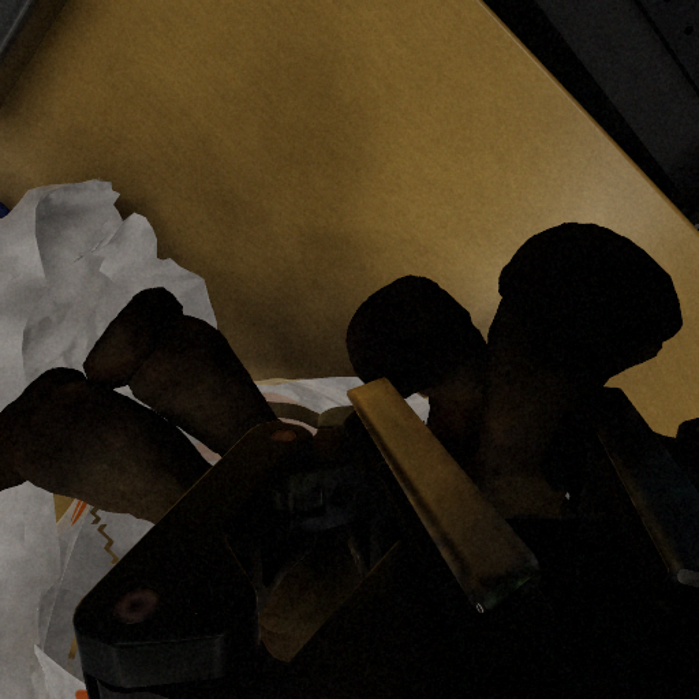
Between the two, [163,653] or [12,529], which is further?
[12,529]

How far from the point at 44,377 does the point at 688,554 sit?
0.152 metres

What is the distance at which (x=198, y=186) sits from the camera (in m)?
0.319

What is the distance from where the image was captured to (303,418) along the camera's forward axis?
39.8 centimetres

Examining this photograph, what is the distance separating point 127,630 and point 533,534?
0.061m

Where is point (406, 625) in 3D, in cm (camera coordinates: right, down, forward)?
(0.7, 3.6, 7.7)

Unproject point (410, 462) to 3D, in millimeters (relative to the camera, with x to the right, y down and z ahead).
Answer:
(10, 19, 97)

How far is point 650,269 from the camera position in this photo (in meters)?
0.108

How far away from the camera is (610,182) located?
303 millimetres

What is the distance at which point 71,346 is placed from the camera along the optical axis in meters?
0.327

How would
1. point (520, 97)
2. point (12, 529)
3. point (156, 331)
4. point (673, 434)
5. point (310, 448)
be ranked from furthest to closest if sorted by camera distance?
point (673, 434) → point (520, 97) → point (12, 529) → point (156, 331) → point (310, 448)

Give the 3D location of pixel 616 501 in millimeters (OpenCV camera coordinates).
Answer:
(44, 25, 96)

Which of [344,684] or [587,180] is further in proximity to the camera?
[587,180]

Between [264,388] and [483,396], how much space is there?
0.730 ft

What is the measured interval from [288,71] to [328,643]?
0.274 meters

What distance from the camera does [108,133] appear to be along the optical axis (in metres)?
0.308

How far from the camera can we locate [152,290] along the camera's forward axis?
0.160m

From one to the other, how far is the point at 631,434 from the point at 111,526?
16.65 inches

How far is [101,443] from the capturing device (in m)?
0.147

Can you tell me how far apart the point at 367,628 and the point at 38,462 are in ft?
0.348

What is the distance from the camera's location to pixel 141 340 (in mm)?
151

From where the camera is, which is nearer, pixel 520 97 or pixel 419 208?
pixel 520 97

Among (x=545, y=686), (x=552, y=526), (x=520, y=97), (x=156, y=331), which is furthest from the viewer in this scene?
(x=520, y=97)
